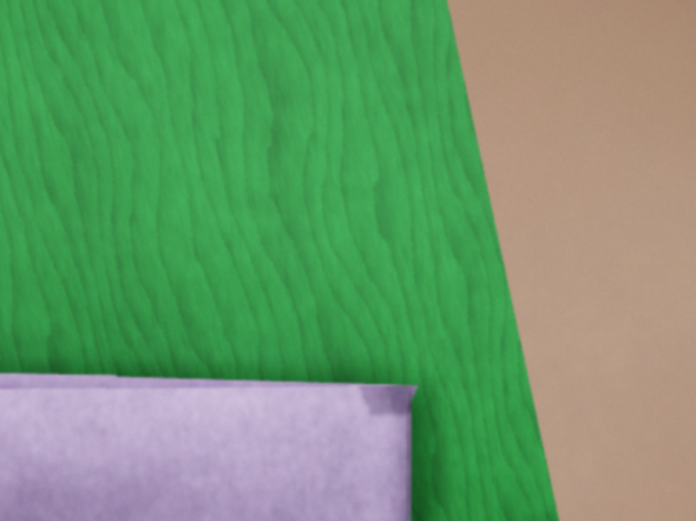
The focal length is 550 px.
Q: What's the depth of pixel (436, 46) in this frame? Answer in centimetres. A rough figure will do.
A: around 12 centimetres
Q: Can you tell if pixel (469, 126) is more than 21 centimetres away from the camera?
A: no
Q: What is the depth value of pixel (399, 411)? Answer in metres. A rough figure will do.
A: around 0.11 metres
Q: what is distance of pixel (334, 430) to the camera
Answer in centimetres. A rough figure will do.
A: around 11 centimetres
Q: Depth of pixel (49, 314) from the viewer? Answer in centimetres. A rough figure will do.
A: around 13 centimetres
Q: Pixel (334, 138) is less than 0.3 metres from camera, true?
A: yes
